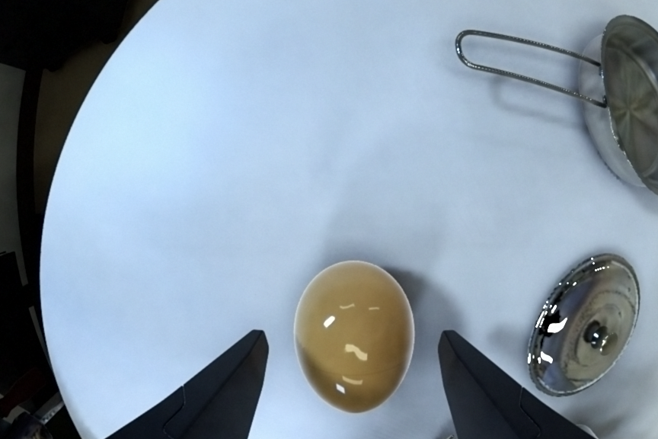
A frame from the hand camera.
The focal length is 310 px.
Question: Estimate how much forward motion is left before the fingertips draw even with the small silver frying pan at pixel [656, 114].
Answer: 7.4 centimetres more.

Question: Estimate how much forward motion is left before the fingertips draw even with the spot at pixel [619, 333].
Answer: 1.6 centimetres more.

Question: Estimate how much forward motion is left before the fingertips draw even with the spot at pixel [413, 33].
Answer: 7.6 centimetres more.

